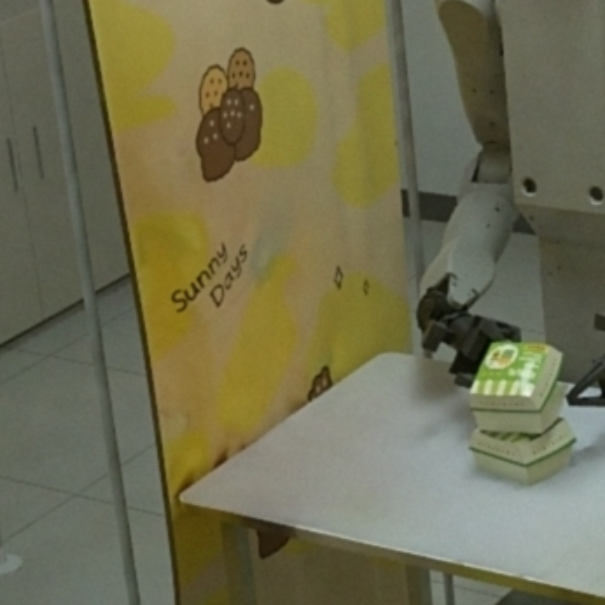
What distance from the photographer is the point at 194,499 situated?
3.75 m

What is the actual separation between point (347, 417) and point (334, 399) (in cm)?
7.7

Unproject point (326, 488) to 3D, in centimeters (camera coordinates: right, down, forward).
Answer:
(3.6, 28.5, 373.6)

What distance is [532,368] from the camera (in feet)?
11.97

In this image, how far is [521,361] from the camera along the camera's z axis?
366.6 centimetres

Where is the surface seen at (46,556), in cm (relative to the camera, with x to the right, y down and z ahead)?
(-55.1, 54.7, 524.8)

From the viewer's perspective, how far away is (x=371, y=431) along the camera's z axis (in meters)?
3.91

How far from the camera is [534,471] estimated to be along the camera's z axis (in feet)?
12.03

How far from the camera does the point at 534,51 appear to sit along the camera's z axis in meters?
3.79

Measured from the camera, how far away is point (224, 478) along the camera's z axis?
3.81 metres

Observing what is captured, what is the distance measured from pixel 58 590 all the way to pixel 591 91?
1.89 metres

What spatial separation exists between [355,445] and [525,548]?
0.46 metres

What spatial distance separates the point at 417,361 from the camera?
13.634 feet

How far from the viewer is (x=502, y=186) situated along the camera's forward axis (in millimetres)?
4184

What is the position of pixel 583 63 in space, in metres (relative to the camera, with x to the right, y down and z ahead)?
(0.428, -0.364, 3.743)
